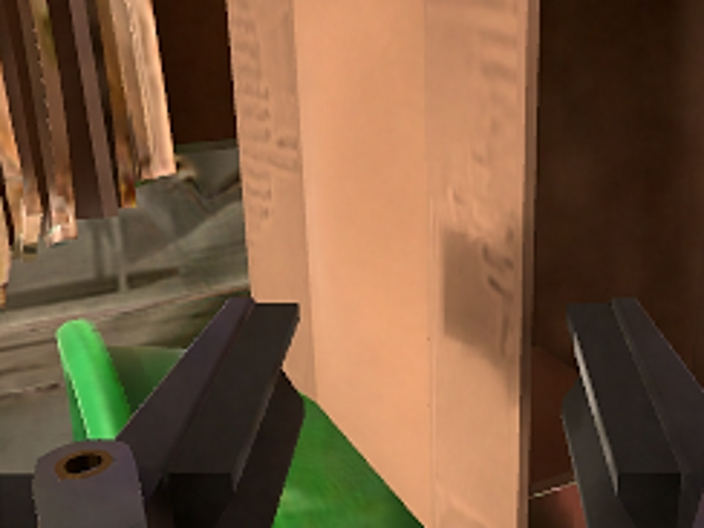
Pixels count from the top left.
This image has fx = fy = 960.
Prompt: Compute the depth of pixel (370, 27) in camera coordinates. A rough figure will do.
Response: It's roughly 21cm from the lens.

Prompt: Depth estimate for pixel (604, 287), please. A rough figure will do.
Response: It's roughly 28cm from the lens.

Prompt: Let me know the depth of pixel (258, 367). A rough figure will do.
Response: Roughly 14cm.

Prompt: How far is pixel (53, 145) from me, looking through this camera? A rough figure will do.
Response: Somewhere near 36cm.

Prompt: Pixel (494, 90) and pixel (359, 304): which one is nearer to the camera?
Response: Closer: pixel (494, 90)

